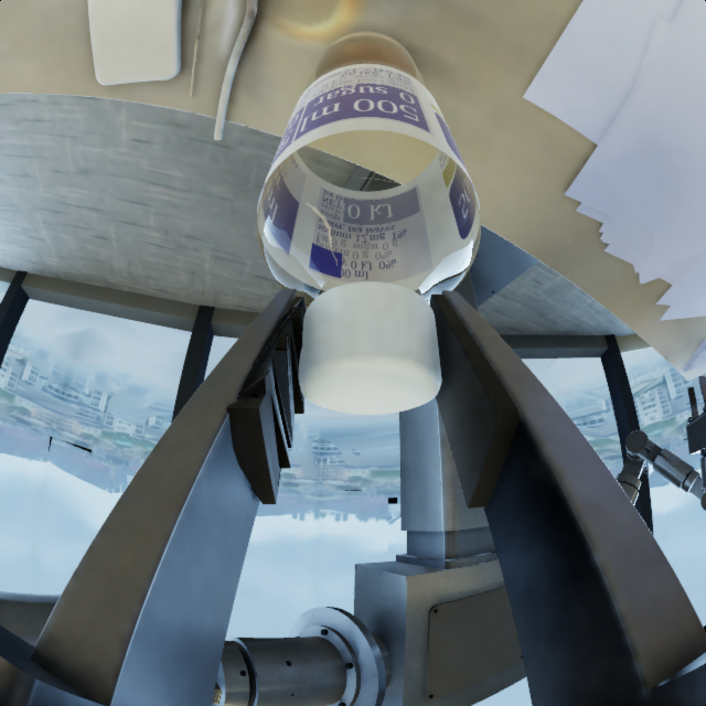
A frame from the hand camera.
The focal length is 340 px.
Input: Please determine how far apart point (356, 584) and the white cord seen at (236, 55) are. Give it in centimetres.
Output: 72.8
Input: Is point (674, 314) less than 29 centimetres out from the lens?
Output: nope
Input: Looking from the camera, how much further away is point (428, 387) than point (523, 568)? Give it in centimetres.
Output: 3.4
Input: Farther one, point (417, 425) or the white cord seen at (236, 55)?
Output: point (417, 425)
Input: How far is point (488, 254) from where the picture was taken? Give it in centimetres.
Output: 81.7
Input: Guess how far point (356, 584) is from the lens. Give it in centimetres.
Output: 52.7
Input: What distance is point (596, 66) from the camera at? Give it in centimetres.
Output: 14.6
